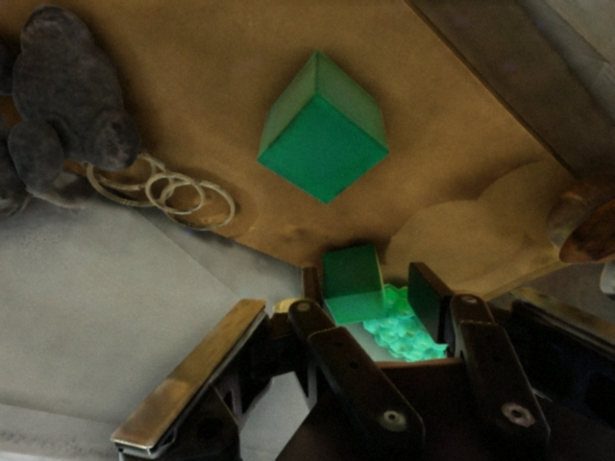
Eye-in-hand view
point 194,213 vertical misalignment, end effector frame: up: 3.1 centimeters
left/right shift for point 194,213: left: 8.3 centimeters
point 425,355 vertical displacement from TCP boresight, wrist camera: down: 5.3 centimeters
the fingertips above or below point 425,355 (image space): above
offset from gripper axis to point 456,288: right: 6.7 centimeters and down: 2.4 centimeters
